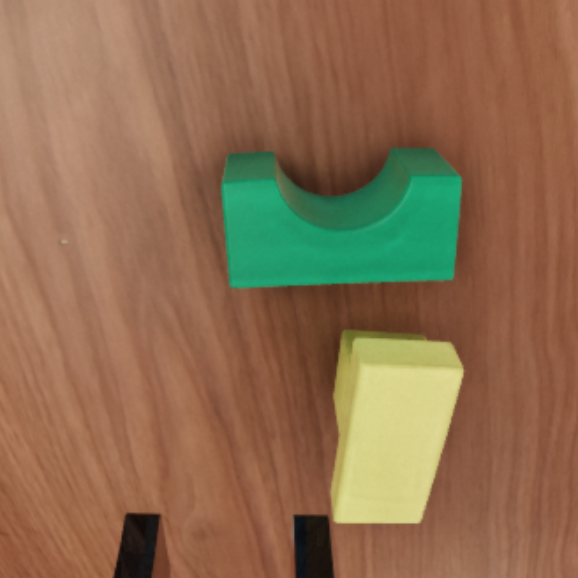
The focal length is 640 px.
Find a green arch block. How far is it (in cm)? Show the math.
Location: (420, 182)
Endpoints: (223, 220), (459, 211)
Span in the image = sqrt((459 - 223)^2 + (220 - 211)^2) = 236 px
Actual span: about 6.1 cm
Distance = focal length * actual span / span in the image = 640 * 6.1 / 236 = 16.5 cm
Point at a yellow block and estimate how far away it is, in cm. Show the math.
Location: (397, 487)
Endpoints: (341, 424), (445, 440)
Span in the image = sqrt((445 - 341)^2 + (440 - 424)^2) = 105 px
Actual span: about 3.0 cm
Distance = focal length * actual span / span in the image = 640 * 3.0 / 105 = 18.3 cm
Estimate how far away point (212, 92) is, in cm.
16.8
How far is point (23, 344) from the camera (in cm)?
21.5
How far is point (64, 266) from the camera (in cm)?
19.8
